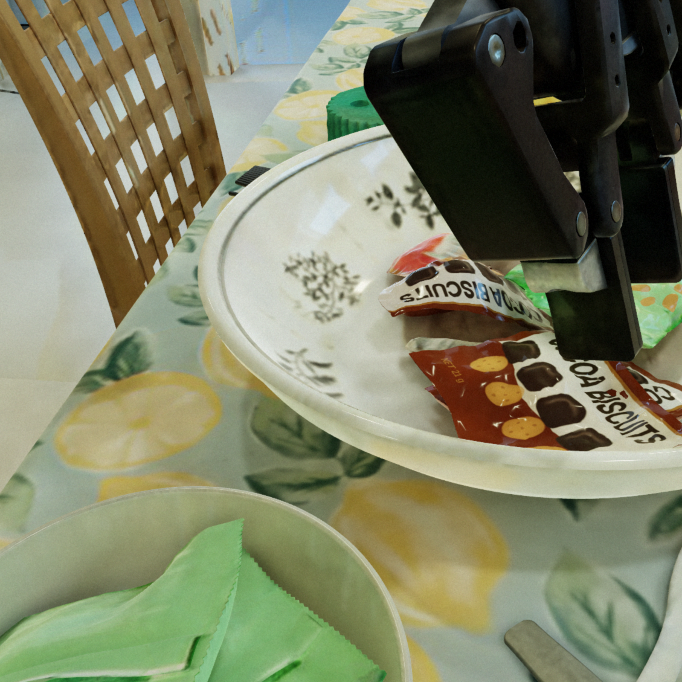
1. How much distance separates the camera from the metal spoon located at (528, 640)?
287 mm
2. I'd like the distance from the camera to pixel (278, 125).
734 mm
3. What's the depth to the chair located at (128, 282)?
861 mm
4. Report the depth difference of pixel (435, 352) with respect to pixel (597, 93).
188 mm
5. distance from camera to pixel (311, 487)?
359 mm
